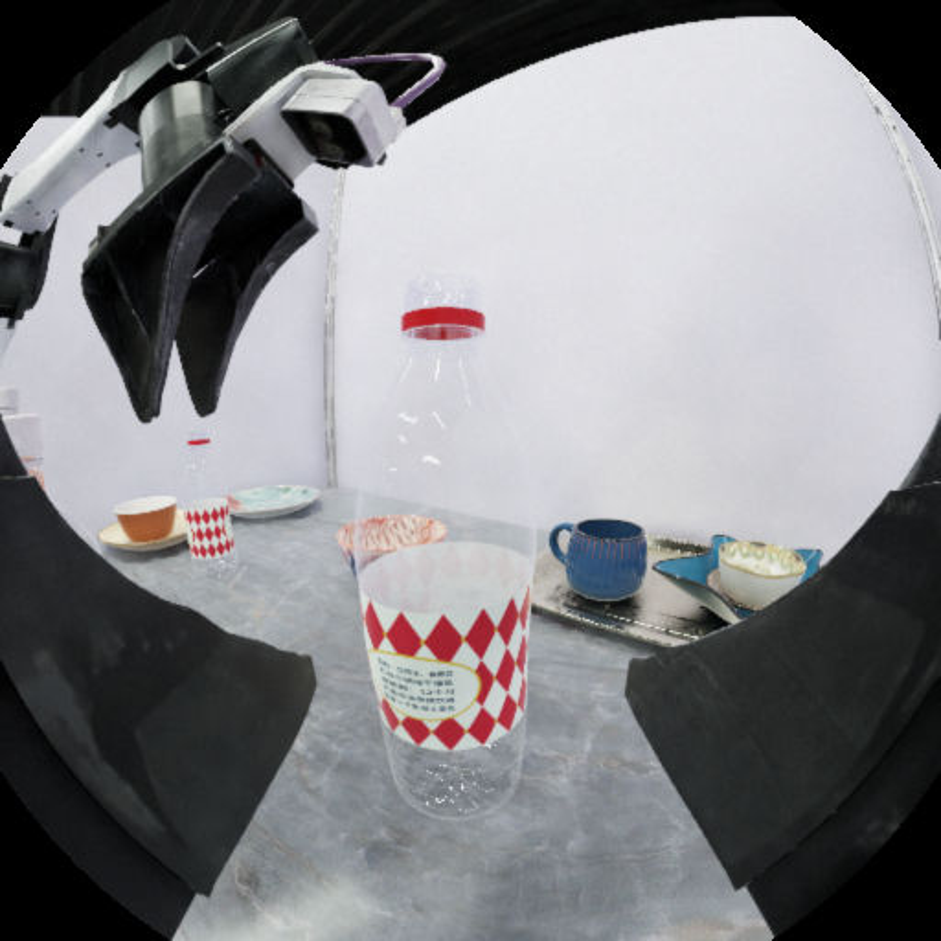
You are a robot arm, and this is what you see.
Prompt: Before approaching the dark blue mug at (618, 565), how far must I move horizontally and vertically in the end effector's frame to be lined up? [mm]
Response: 132 mm right / 73 mm down.

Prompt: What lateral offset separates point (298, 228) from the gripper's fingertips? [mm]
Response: 90 mm left.

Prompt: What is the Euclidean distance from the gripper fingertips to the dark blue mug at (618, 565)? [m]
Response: 0.272 m.

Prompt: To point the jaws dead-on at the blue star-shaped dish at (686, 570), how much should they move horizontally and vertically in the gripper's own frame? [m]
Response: 0.210 m right / 0.086 m down.

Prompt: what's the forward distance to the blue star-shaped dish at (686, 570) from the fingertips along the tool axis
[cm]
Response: 22.9 cm.

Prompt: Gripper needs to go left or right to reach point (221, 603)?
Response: Left.

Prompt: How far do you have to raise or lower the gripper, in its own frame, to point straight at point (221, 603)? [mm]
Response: 122 mm down.

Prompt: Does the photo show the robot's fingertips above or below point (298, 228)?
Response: Below.

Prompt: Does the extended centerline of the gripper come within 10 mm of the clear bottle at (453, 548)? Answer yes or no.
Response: No.

